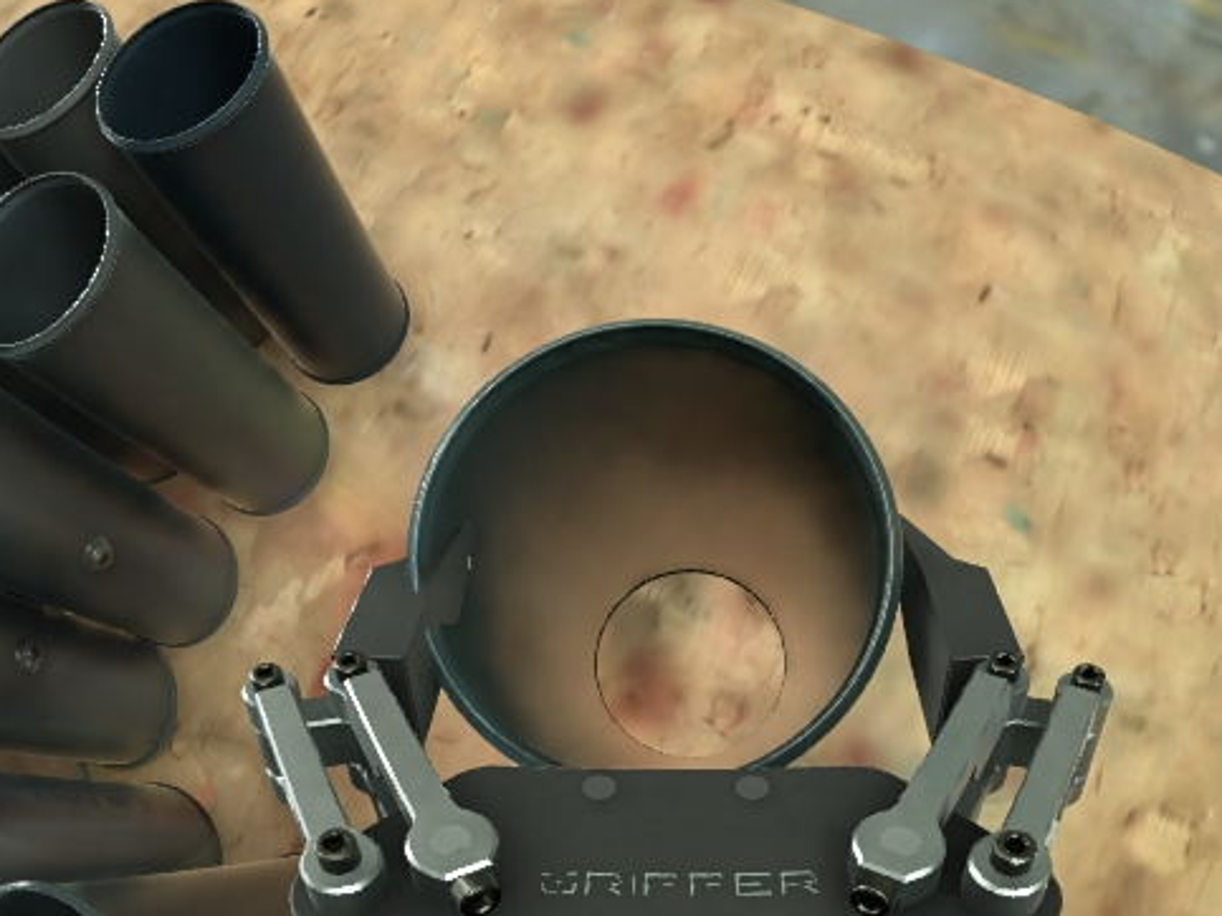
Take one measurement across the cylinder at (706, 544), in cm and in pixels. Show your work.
Actual span ≈ 8.9 cm
Edge pixels: (407, 544), (903, 544)
Apparent span = 903 - 407 = 496 px
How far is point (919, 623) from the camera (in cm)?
17.2
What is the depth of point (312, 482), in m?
0.592
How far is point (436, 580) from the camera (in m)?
0.172
